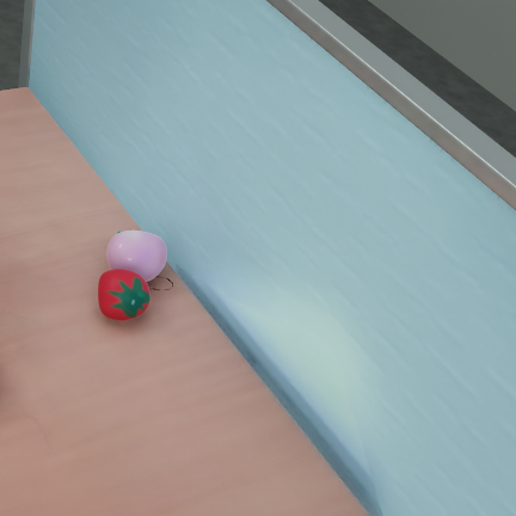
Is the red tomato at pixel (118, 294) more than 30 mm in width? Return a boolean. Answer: True
